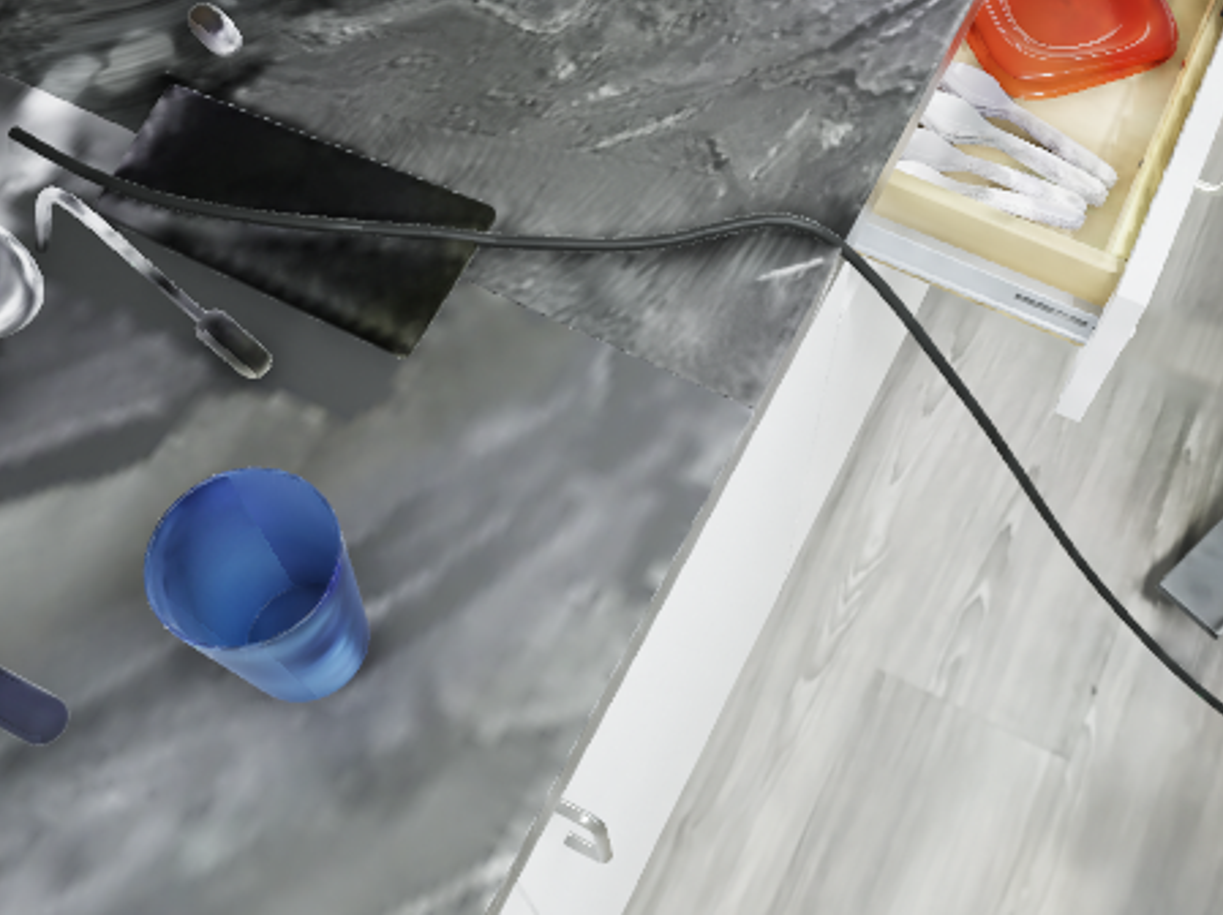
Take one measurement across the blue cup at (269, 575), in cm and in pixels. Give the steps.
Real size ~ 7.8 cm
Edge pixels: (216, 661), (321, 495)
Size in pixels = sqrt((321 - 216)**2 + (661 - 495)**2) = 196 px
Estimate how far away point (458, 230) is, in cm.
77.7
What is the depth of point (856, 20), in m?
0.87
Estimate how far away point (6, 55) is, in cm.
84.2
